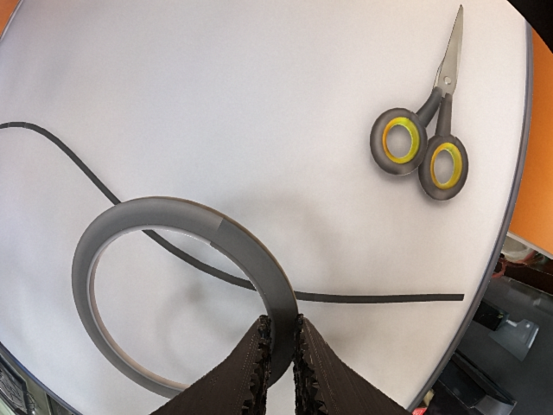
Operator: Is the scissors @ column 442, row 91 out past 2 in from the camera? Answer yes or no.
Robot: Yes
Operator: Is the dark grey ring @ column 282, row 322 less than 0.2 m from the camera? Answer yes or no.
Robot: Yes
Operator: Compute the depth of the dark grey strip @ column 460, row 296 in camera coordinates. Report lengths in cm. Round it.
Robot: 15 cm
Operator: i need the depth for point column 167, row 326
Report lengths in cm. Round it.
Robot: 17 cm
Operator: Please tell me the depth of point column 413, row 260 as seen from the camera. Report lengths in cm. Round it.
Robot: 16 cm
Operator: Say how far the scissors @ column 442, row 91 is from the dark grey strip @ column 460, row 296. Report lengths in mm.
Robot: 139 mm
